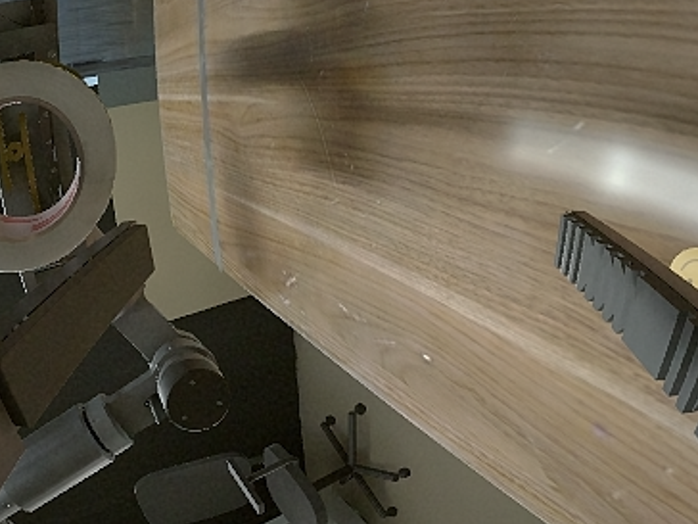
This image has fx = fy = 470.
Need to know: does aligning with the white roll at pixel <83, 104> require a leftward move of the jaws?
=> Yes.
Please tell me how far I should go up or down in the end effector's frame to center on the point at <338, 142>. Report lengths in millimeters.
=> Down: 13mm.
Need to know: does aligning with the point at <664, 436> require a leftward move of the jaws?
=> No.
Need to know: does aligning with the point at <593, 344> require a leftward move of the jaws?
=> No.
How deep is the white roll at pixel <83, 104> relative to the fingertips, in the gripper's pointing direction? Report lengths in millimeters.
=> 41mm.
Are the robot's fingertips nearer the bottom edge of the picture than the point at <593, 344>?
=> No.
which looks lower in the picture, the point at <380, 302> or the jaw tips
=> The point at <380, 302>.
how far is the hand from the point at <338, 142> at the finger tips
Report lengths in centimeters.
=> 23.6cm.
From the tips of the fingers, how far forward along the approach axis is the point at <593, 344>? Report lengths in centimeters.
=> 7.3cm.
